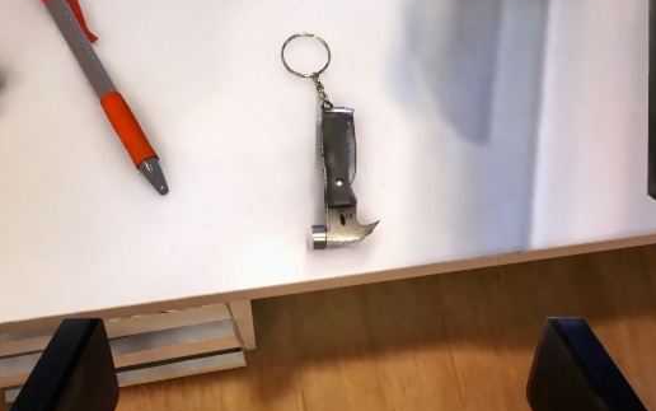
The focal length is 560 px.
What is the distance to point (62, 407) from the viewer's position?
0.284ft

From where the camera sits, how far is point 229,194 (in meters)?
0.269

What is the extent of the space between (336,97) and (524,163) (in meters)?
0.102

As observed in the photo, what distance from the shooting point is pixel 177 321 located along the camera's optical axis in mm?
451

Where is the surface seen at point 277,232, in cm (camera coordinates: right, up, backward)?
(-2.4, -1.3, -26.6)

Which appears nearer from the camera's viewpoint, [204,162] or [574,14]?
[204,162]

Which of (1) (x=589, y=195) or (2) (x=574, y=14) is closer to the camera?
(1) (x=589, y=195)

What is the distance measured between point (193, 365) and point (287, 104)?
1.878 feet

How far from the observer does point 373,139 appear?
28.7cm

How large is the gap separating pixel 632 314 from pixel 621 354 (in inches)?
3.12

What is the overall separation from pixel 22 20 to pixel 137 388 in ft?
2.495

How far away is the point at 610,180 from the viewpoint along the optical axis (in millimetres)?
296

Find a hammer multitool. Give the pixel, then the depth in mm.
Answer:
[342, 157], 266 mm

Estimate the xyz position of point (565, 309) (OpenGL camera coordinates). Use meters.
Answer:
(0.436, -0.194, -1.044)

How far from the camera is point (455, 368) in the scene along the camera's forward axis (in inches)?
38.81

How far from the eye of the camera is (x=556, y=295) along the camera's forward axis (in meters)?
1.050

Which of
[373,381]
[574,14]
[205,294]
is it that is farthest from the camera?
[373,381]

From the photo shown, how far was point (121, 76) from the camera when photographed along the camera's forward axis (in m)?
0.281
